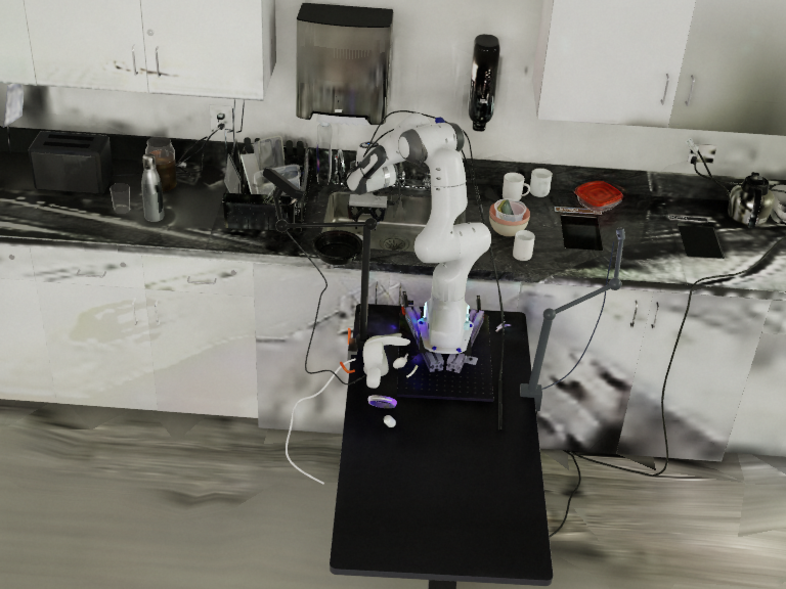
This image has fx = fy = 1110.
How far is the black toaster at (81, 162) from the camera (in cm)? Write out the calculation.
Real size ≈ 30.1 cm
Endpoints: (29, 159), (112, 165)
Apparent size = √((112 − 29)² + (165 − 159)²) = 83 px
Depth = focal length × real size ÷ apparent size = 1110 × 30.1 ÷ 83 = 402.5 cm
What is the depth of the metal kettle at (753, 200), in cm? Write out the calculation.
Real size ≈ 18.0 cm
Endpoints: (733, 220), (768, 186)
Apparent size = √((768 − 733)² + (220 − 186)²) = 49 px
Depth = focal length × real size ÷ apparent size = 1110 × 18.0 ÷ 49 = 407.8 cm
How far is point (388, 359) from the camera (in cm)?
367.6
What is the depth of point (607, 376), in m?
4.177
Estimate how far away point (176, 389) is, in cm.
433.4
